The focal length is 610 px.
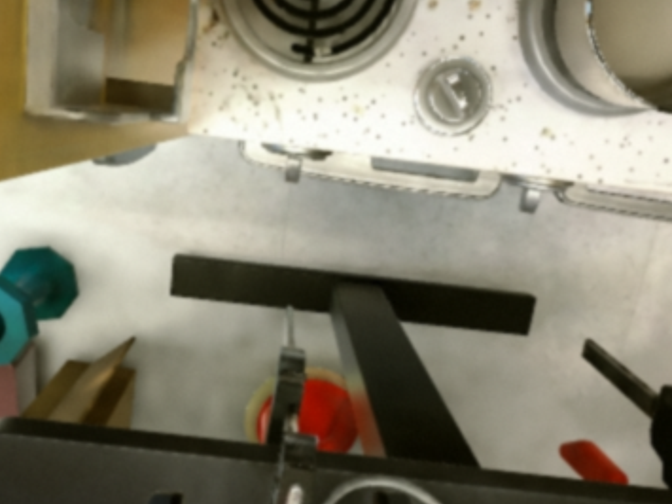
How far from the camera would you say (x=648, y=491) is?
1.218ft

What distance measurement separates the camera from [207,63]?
1.358 ft

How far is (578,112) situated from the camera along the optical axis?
0.445 metres

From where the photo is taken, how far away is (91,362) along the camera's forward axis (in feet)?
3.420

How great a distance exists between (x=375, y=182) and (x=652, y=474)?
0.940m

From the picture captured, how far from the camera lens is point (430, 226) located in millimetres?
1042

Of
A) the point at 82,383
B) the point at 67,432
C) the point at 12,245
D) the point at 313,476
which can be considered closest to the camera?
the point at 313,476

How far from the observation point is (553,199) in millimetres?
1051

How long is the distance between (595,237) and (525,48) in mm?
720

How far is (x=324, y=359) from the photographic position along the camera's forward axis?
107.9cm

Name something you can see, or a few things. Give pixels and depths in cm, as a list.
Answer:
- teal stand (21, 296): 80.6 cm

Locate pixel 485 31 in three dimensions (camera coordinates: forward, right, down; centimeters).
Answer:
(42.7, 9.8, -14.8)

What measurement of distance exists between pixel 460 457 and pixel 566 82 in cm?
30.1

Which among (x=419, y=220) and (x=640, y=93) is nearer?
(x=640, y=93)

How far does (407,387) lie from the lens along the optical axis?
640mm

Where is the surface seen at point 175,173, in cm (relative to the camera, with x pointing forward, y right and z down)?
(98.2, -26.6, -12.9)

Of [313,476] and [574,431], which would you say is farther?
[574,431]

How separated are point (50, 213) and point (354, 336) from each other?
0.568m
